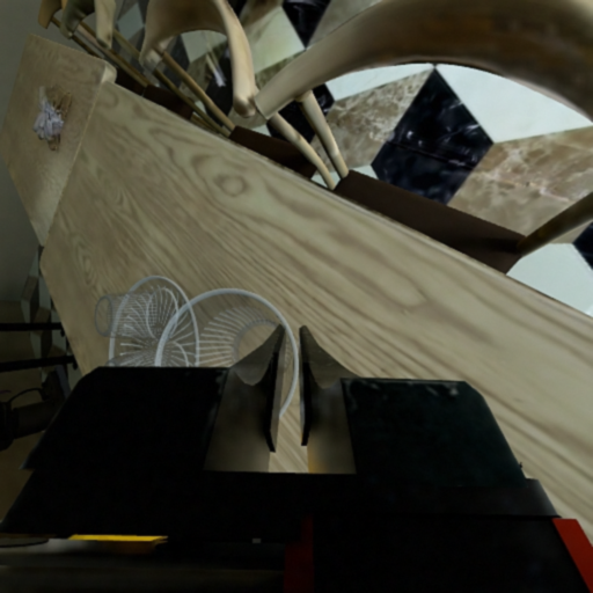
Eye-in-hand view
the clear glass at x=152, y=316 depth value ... 319 millimetres
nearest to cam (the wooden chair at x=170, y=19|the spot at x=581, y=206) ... the spot at x=581, y=206
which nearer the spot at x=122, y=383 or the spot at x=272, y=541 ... the spot at x=122, y=383
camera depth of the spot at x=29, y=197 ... 840 millimetres
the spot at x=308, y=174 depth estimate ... 590 millimetres
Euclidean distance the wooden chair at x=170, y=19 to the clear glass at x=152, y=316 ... 617 millimetres
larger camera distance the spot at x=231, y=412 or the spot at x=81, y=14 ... the spot at x=81, y=14
